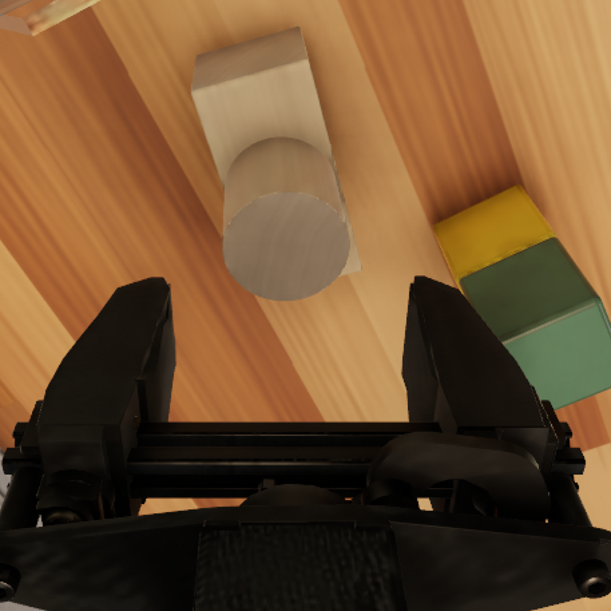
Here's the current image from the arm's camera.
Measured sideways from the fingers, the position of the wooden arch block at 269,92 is four millimetres left.
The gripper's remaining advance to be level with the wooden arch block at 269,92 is thirty-three millimetres.
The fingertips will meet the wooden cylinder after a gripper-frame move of five millimetres left, twenty-nine millimetres up and six millimetres forward.
